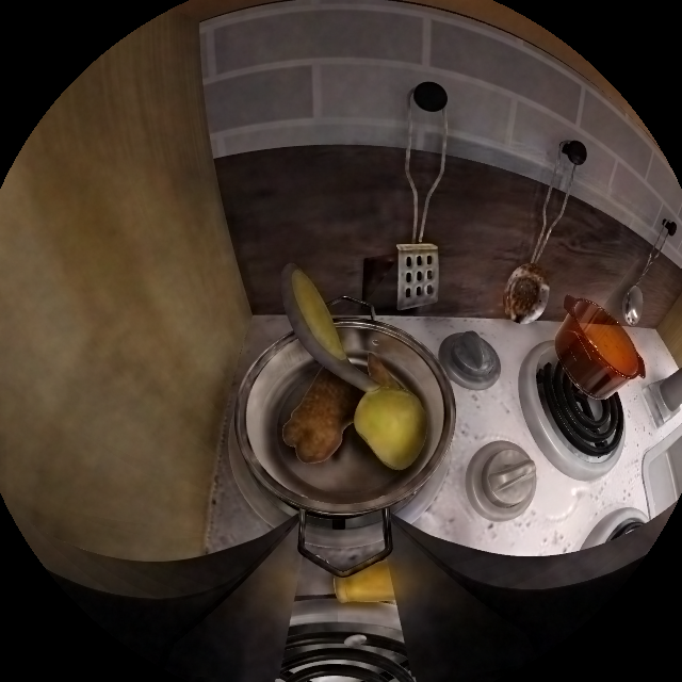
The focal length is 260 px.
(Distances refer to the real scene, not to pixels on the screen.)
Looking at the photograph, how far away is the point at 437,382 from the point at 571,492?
5.78 inches

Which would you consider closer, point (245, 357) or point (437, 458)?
point (437, 458)

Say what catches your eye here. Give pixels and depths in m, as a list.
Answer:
- silver hanging ladle [629,309]: 0.171 m
- hanging strainer ladle [531,269]: 0.161 m
- silver hanging slotted spatula [402,304]: 0.170 m
- stove knob [510,473]: 0.106 m
- clear brown orange pot [598,361]: 0.116 m

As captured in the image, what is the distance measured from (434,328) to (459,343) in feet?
0.102

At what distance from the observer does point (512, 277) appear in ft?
0.536

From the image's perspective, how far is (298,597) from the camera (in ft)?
0.275

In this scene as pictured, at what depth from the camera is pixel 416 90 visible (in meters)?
0.076

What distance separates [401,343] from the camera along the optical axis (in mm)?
131

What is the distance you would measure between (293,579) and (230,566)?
0.046m

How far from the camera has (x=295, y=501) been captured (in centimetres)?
8.0

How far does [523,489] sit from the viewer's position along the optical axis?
106 mm

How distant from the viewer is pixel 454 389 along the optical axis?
16.8 cm

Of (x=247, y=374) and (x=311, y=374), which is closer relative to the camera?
(x=247, y=374)

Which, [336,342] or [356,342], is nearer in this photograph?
[336,342]

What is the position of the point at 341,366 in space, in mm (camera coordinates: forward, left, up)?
(117, 0, -11)

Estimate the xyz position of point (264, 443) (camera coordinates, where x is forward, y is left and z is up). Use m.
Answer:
(0.119, 0.038, -0.052)

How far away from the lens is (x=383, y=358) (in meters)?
0.149

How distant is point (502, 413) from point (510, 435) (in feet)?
0.056
